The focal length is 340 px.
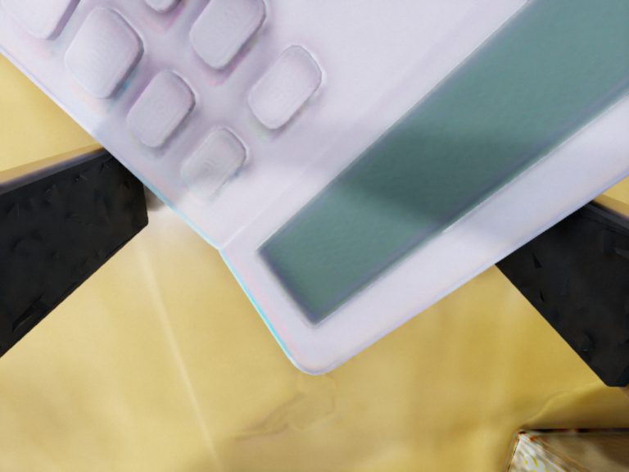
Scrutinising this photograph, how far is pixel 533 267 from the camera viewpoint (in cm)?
6.9

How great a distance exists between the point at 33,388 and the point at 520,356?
187 mm

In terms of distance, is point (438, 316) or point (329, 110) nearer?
point (329, 110)

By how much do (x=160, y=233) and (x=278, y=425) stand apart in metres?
0.094

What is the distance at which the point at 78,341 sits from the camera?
0.405 feet

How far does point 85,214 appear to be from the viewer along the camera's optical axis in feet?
0.222

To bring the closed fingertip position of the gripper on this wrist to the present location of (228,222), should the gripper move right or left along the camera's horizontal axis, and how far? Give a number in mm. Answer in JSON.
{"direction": "left", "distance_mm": 19}

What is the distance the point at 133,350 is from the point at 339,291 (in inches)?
3.74

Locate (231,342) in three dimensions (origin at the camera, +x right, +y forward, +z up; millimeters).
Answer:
(-30, 123, -39)

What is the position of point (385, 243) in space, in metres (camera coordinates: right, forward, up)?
(0.014, 0.067, -0.002)

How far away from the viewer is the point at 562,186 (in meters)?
0.056

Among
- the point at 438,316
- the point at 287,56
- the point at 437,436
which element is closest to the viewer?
the point at 287,56

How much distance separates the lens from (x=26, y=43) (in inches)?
2.63

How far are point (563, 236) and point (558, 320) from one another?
0.050 ft

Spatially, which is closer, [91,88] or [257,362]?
[91,88]

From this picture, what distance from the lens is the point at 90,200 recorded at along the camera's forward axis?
0.069m

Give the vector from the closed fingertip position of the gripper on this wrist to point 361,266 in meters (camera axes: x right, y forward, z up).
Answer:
(0.010, -0.023, -0.018)

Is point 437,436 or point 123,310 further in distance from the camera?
point 437,436

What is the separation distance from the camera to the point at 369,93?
0.218ft

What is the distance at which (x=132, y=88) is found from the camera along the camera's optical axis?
0.069 m

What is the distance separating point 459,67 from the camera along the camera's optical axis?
0.061m

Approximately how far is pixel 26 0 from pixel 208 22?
3.3cm

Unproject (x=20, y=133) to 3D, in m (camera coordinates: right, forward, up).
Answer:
(-0.079, 0.091, 0.028)

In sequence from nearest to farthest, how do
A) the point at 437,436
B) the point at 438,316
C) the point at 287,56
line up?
the point at 287,56 → the point at 438,316 → the point at 437,436

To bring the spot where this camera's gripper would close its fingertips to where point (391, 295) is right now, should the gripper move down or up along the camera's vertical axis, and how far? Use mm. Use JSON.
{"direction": "down", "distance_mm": 23}

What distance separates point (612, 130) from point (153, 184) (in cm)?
8.6

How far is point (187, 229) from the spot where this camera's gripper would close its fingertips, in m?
0.041
